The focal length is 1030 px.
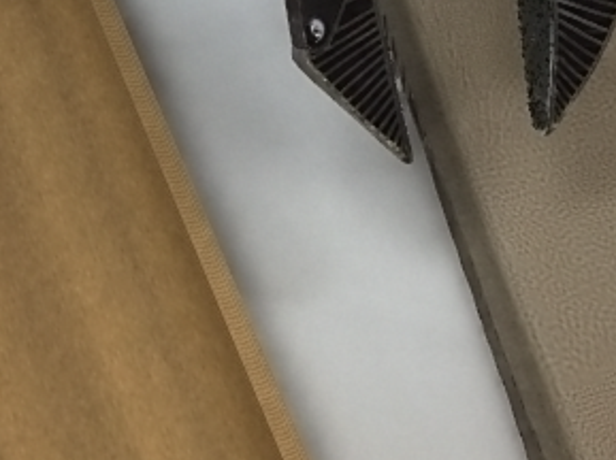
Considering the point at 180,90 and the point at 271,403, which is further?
the point at 180,90

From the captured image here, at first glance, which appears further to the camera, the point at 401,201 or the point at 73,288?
the point at 401,201

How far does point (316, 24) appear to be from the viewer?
330 mm

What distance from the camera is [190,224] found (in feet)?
1.179

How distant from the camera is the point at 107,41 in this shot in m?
0.383

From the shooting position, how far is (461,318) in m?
0.386

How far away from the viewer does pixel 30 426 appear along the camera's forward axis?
13.56 inches

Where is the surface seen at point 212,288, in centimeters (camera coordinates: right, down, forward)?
(-3.3, 2.0, 35.2)

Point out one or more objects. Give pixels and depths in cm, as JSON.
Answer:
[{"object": "wooden tray wall", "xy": [192, 218], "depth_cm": 36.0}]

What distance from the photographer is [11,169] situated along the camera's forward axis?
1.236 ft

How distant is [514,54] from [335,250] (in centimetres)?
11.3

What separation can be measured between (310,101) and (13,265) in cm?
13.2

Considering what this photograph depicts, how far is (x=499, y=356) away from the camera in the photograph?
14.89 inches

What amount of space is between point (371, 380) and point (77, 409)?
0.104 m

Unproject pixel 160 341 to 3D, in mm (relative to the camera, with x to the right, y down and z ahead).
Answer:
(-52, 39, 360)

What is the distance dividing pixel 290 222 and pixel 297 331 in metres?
0.043

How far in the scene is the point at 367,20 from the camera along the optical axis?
334 mm

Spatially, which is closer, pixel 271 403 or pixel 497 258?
pixel 271 403
